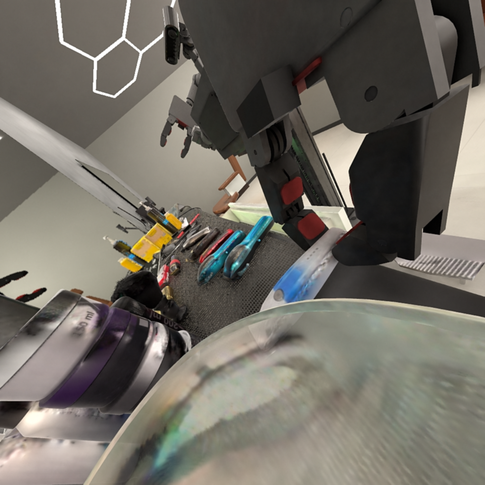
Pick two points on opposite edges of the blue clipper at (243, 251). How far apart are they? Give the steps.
Physical size ≈ 17.1 cm
Edge pixels: (226, 281), (265, 216)
Apparent size = sqrt((265 - 226)^2 + (281 - 216)^2) = 76 px
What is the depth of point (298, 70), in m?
0.10
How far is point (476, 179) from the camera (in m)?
1.06
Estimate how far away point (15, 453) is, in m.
0.16
